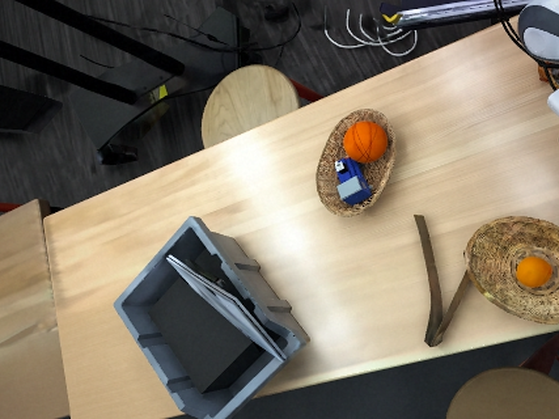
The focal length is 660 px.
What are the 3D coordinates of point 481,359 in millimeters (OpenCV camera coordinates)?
(675, 502, 2204)

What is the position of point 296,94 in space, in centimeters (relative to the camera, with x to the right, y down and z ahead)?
(4.8, -32.1, 186.5)

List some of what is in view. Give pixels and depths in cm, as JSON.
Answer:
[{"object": "thin rectangular panel", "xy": [220, 300], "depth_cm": 126.3}, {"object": "brown basket", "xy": [553, 235], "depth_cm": 117.6}, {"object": "grey plastic storage bin", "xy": [237, 274], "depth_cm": 133.8}, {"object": "brown bent strip", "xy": [436, 329], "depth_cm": 127.3}, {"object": "stool", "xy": [492, 398], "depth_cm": 150.9}]

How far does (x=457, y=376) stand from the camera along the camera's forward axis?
2.237 metres

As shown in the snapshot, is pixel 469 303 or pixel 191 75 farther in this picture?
pixel 191 75

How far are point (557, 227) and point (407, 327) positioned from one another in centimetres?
35.3

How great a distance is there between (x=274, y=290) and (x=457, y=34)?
1.366 m

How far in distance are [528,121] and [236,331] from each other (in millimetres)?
715

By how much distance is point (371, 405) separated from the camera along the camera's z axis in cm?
237.7

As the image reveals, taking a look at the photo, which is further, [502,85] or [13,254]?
[13,254]

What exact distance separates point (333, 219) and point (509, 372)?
0.543 meters

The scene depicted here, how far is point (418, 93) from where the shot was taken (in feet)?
4.468

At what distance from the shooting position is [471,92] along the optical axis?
1307 mm

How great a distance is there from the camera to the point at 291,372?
143.3 centimetres

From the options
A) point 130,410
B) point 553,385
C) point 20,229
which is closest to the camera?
point 553,385

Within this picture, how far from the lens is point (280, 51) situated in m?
2.732

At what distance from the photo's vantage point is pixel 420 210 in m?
1.332

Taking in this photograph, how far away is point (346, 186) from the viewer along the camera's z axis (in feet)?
4.372
